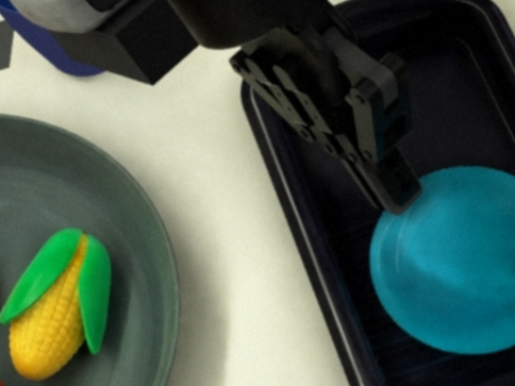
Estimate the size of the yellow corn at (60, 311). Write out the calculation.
Real span ~ 7.8 cm
Edge pixels: (23, 376), (101, 242)
Span in the image = sqrt((101 - 23)**2 + (376 - 242)**2) = 155 px
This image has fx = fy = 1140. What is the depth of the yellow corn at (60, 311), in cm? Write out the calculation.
Distance from the camera = focal length * real span / span in the image = 1140 * 7.8 / 155 = 57.4 cm
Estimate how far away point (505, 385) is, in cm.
55.1
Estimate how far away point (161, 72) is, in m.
0.442
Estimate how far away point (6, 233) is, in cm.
62.0
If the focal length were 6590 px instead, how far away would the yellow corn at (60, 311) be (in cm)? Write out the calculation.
Distance from the camera = focal length * real span / span in the image = 6590 * 7.8 / 155 = 331.6 cm
